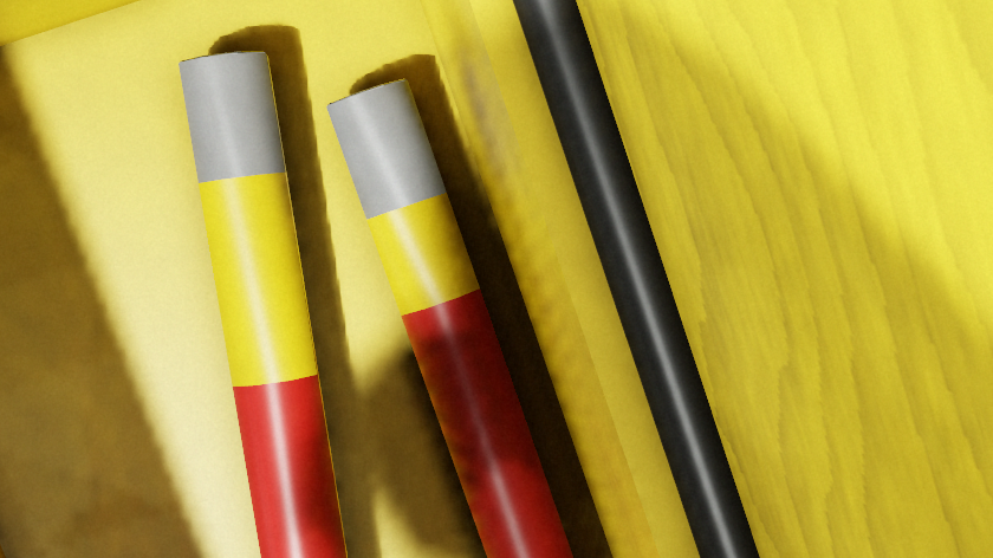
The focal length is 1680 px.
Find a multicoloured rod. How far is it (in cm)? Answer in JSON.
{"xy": [227, 183], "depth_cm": 19.3}
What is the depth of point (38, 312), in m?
0.207
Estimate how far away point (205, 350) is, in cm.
21.0
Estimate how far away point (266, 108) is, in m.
0.195
